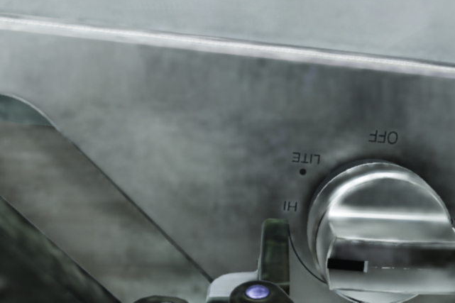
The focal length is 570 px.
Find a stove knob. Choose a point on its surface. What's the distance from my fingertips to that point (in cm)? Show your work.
Where the fingertips would meet: pixel (383, 240), depth ≈ 17.1 cm
Stove knob: pixel (384, 251), depth ≈ 15.0 cm
Forward = object depth - fingertip depth = 15.0 - 17.1 = -2.1 cm
Right of the fingertips ≈ -0.4 cm
Down from the fingertips ≈ 0.0 cm
Distance = sqrt(forward^2 + right^2 + down^2) = sqrt((-2.1)^2 + (-0.4)^2 + 0.0^2) = 2.1 cm
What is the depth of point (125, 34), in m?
0.173
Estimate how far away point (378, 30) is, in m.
0.182
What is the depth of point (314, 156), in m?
0.184
